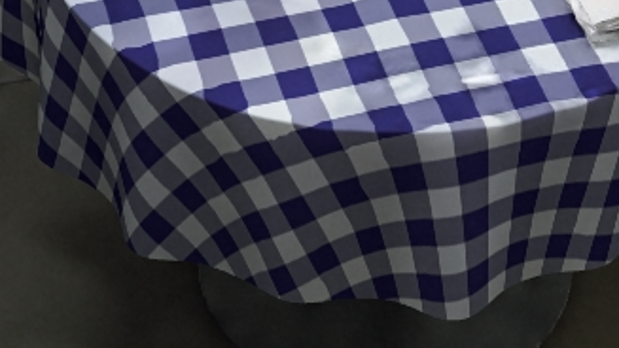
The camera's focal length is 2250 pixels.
(1) Report the depth value at pixel 608,76. [metres] No need to be exact. Tell me briefly.
Solution: Estimated at 2.6m.
(2) Report the depth value at pixel 356,6. [metres] No need to be exact. Tell me briefly.
Solution: Estimated at 2.7m.
(3) Report the depth value at pixel 231,154. [metres] No need to be exact. Tell me briefly.
Solution: Estimated at 2.6m.
(4) Report the depth value at pixel 288,305. [metres] No need to be exact. Tell me briefly.
Solution: Estimated at 3.3m.
(5) Report the depth value at pixel 281,173. [metres] No need to be exact. Tell me briefly.
Solution: Estimated at 2.6m.
(6) Report the depth value at pixel 394,72. [metres] No need to be exact. Tell me briefly.
Solution: Estimated at 2.6m.
(7) What's the as-the-crow-flies distance from pixel 281,173 to pixel 288,305, in metres? No need to be exact. Tell me briefly.
Solution: ~0.7m
